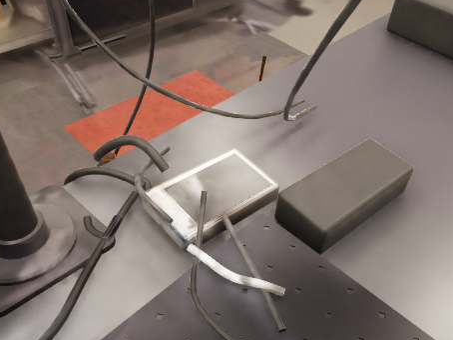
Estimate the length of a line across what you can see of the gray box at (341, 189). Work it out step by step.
Physical span ≈ 5.6 cm
Endpoints: (323, 165), (365, 220)
Apparent span = sqrt((365 - 323)^2 + (220 - 165)^2) = 69 px
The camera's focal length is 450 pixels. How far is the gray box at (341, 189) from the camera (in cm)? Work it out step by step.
Depth = focal length * physical span / apparent span = 450 * 5.6 / 69 = 36.5 cm
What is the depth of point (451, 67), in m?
0.563
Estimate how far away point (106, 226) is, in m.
0.339
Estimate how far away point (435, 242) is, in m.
0.361
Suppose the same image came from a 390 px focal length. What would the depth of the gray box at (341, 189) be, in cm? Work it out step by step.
Depth = focal length * physical span / apparent span = 390 * 5.6 / 69 = 31.7 cm
